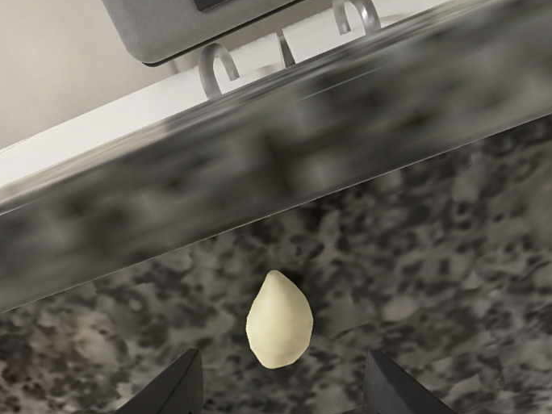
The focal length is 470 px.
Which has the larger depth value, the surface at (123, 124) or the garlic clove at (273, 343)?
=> The surface at (123, 124).
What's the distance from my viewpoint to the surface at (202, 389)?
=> 4.4 inches.
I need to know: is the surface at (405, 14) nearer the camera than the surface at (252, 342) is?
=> No.
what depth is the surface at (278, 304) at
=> 5.0 inches.
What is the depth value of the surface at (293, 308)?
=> 5.0 inches.
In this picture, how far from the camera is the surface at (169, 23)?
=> 28.8 inches.
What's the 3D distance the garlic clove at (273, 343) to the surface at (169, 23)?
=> 27.5 inches.
